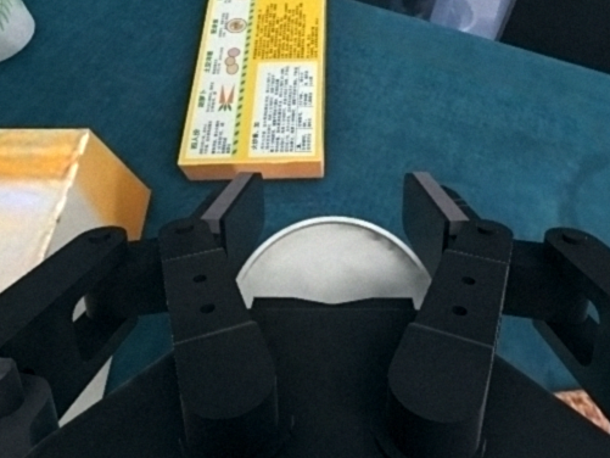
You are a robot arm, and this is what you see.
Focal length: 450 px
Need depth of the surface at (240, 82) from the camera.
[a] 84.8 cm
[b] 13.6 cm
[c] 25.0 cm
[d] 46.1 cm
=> c
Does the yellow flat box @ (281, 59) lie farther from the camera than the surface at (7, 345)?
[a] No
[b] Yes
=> b
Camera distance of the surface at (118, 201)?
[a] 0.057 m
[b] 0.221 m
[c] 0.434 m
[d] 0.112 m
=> b
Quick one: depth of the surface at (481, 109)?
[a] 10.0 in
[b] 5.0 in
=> a
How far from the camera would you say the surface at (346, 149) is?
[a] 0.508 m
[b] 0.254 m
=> b
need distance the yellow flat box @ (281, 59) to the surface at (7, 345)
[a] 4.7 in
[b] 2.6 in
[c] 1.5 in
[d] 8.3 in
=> d
